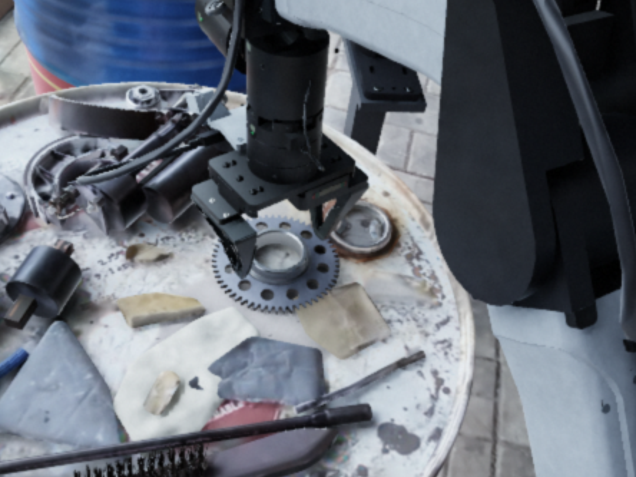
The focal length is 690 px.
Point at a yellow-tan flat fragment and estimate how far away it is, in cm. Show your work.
Position in the image: (153, 302)
Endpoints: (121, 314), (195, 299)
Apparent span = sqrt((195 - 121)**2 + (314 - 299)**2) = 76 px
True span ~ 6.4 cm
Depth = focal length * true span / apparent span = 690 * 6.4 / 76 = 58.1 cm
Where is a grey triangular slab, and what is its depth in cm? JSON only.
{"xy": [56, 373], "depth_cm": 54.9}
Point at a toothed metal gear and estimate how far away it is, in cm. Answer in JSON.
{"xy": [262, 280], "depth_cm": 62.4}
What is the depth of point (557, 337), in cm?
27.7
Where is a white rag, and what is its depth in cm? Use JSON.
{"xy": [201, 404], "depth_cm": 54.7}
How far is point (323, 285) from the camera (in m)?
0.633
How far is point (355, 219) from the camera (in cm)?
69.0
